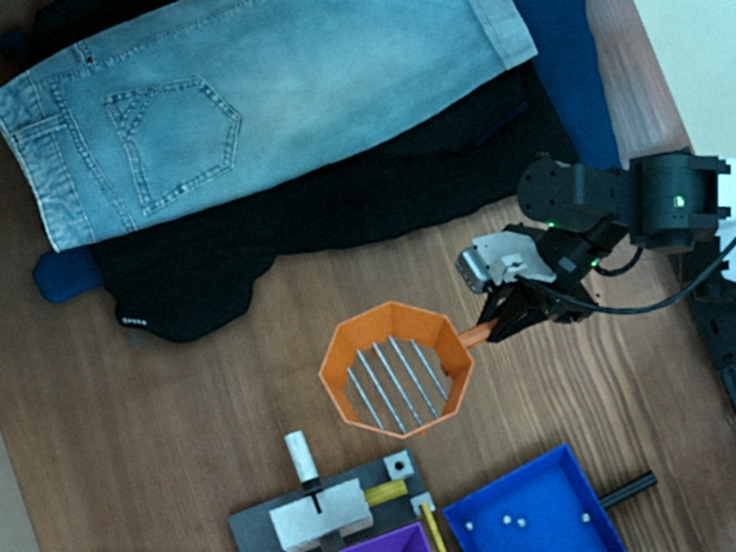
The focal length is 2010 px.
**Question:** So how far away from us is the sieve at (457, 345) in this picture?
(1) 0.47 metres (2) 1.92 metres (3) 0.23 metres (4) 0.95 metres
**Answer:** (2) 1.92 metres

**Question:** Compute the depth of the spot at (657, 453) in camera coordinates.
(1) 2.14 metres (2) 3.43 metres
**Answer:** (1) 2.14 metres

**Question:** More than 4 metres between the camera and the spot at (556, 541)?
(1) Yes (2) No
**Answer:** (2) No

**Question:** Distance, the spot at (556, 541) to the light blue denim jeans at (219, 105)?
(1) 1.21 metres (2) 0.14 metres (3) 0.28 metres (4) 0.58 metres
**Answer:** (4) 0.58 metres

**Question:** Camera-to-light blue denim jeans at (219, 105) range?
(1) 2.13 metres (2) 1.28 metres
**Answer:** (1) 2.13 metres

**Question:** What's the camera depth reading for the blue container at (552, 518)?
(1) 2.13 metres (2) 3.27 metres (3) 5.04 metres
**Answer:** (1) 2.13 metres

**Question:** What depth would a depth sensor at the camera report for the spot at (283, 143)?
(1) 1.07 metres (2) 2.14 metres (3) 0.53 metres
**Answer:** (2) 2.14 metres

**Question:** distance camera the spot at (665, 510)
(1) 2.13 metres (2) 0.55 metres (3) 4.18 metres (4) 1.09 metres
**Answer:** (1) 2.13 metres

